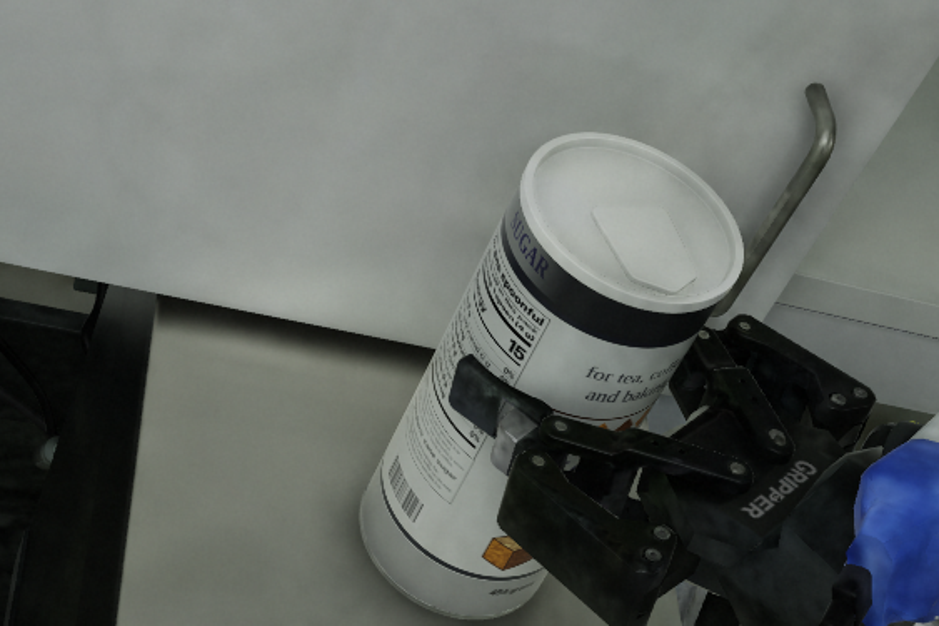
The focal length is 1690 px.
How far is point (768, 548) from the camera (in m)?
0.519
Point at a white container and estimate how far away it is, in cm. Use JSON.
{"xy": [641, 244], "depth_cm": 54.5}
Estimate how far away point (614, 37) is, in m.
0.619
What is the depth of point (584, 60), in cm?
62.5
